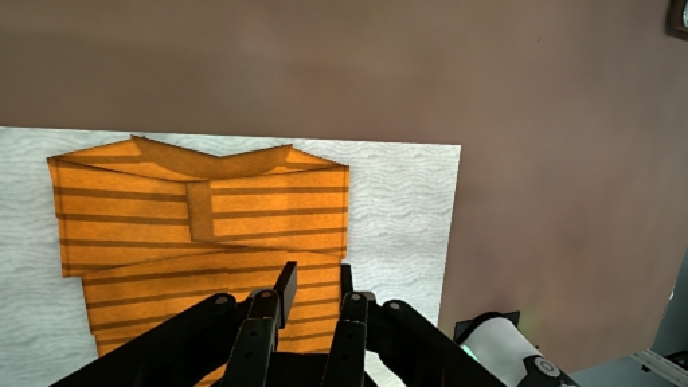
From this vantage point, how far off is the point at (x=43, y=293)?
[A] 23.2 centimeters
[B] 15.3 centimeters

[A] 23.2 centimeters

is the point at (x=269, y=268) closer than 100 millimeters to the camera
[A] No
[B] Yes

[A] No

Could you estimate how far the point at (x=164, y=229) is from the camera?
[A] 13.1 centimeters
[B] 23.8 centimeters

[B] 23.8 centimeters

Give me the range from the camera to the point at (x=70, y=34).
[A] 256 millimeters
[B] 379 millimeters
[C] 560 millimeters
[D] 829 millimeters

[A] 256 millimeters

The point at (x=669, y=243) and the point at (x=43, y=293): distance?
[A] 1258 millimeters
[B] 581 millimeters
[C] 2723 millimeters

[A] 1258 millimeters

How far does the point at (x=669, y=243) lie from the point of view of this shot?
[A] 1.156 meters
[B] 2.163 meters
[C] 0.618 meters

[C] 0.618 meters

